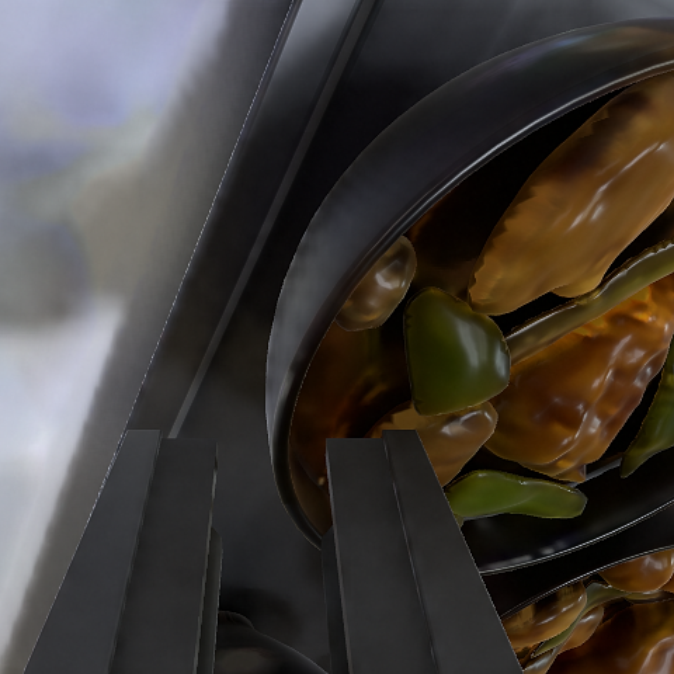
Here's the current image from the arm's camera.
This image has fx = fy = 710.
gripper to the food at pixel (466, 493): go left or go right?

right

gripper to the spot at (639, 308): go left or go right?

right

gripper to the spot at (532, 419): go left or go right?

right

